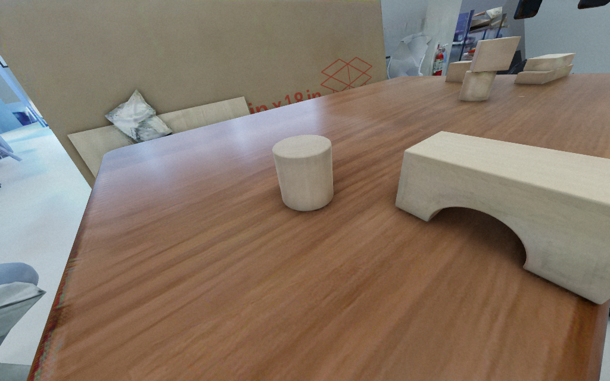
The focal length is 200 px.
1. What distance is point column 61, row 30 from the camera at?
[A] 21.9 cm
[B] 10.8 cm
[A]
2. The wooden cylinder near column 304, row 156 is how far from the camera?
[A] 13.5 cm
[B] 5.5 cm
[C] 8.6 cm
[C]
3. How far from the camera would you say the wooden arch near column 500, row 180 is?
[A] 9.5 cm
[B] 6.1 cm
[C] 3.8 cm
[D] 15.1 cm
[B]
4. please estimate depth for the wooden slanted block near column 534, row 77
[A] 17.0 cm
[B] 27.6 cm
[B]
